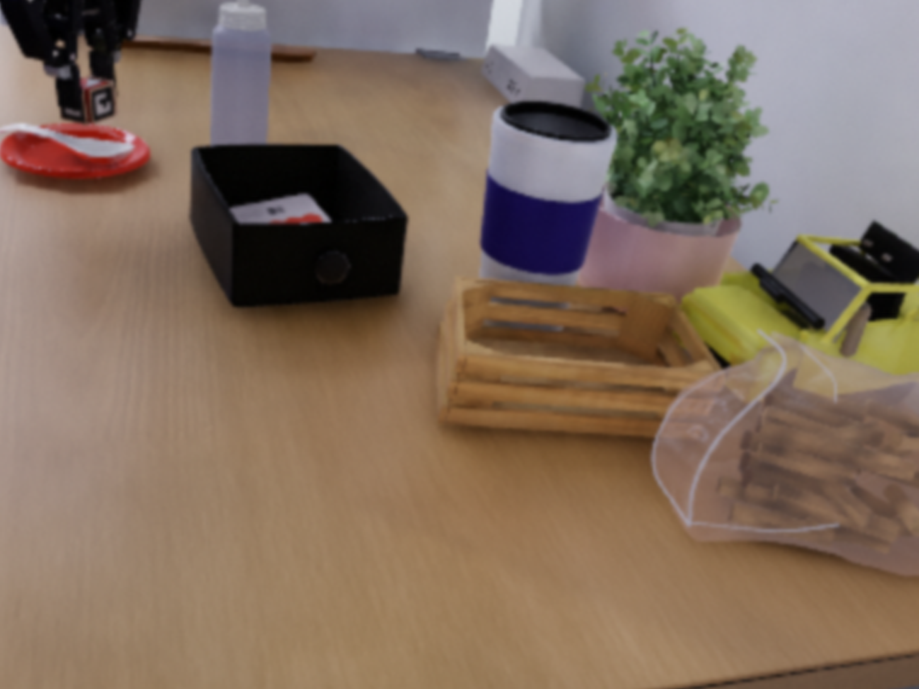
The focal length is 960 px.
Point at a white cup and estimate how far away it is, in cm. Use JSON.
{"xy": [526, 189], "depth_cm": 66.0}
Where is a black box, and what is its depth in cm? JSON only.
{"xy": [368, 230], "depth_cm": 71.6}
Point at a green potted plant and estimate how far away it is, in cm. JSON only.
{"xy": [661, 189], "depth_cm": 71.9}
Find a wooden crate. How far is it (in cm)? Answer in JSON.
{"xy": [499, 359], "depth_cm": 59.3}
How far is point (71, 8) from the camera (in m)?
0.74
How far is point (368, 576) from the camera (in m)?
0.48
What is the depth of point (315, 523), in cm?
51.4
